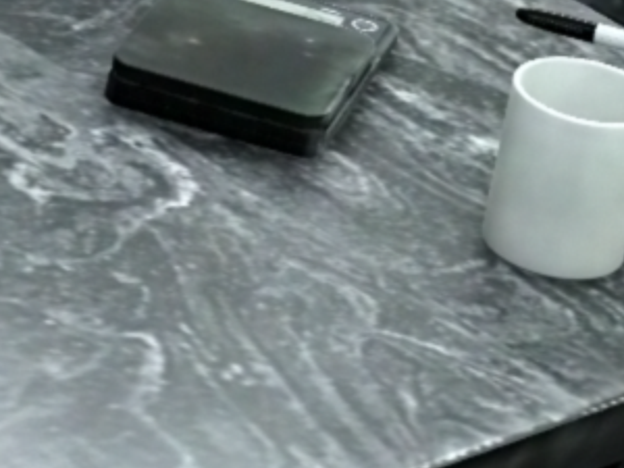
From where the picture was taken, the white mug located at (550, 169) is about 7 feet away.
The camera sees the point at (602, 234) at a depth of 8 feet.
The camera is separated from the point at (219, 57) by 8 feet.
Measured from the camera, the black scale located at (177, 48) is 8 feet away.
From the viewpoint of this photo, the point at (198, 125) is 8 feet away.
